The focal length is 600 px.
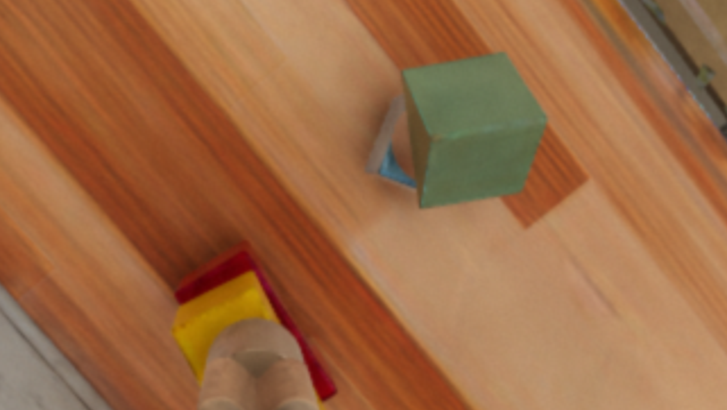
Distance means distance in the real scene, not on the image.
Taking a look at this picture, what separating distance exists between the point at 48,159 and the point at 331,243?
0.113m

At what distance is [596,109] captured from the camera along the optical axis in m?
0.251

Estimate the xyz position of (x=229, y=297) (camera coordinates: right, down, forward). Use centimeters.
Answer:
(-4.0, 2.8, 17.3)

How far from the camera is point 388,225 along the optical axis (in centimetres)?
23.9

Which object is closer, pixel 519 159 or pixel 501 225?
pixel 519 159

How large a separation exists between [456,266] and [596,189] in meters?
0.061

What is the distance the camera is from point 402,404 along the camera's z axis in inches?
9.66

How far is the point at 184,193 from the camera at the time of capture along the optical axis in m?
0.222

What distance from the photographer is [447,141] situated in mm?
158

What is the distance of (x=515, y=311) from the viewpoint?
251mm

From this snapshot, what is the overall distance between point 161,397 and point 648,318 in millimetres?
195

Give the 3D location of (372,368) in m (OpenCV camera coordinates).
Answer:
(0.001, 0.065, 0.242)

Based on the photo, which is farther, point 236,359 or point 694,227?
point 694,227

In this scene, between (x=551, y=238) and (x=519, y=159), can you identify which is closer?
(x=519, y=159)

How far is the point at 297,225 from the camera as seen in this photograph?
0.232m

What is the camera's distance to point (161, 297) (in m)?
0.223

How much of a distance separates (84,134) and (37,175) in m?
0.024
